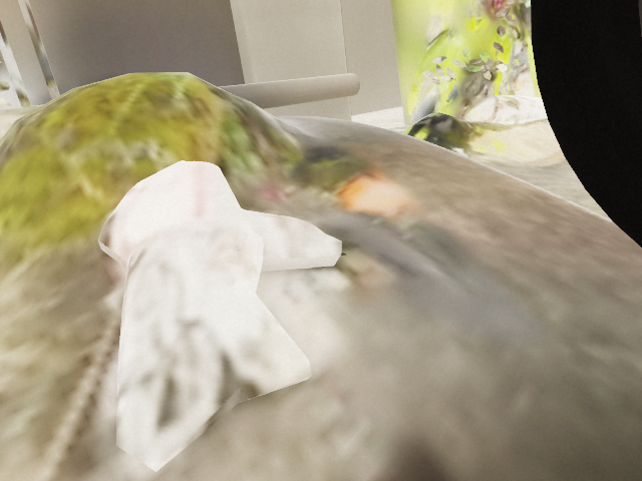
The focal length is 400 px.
measured depth of the crumpled white bag located at (230, 340) - 7.4 inches
depth reading for the point at (268, 264) - 9.8 inches
camera-nearest of the point at (336, 250) and the point at (250, 296) - The point at (250, 296)
the crumpled white bag located at (230, 340) to the point at (243, 374) dist - 0.7 inches
viewer distance to the point at (145, 419) - 6.7 inches
spatial distance the point at (268, 264) to the point at (182, 396) - 3.8 inches
the point at (243, 374) observed depth - 7.4 inches
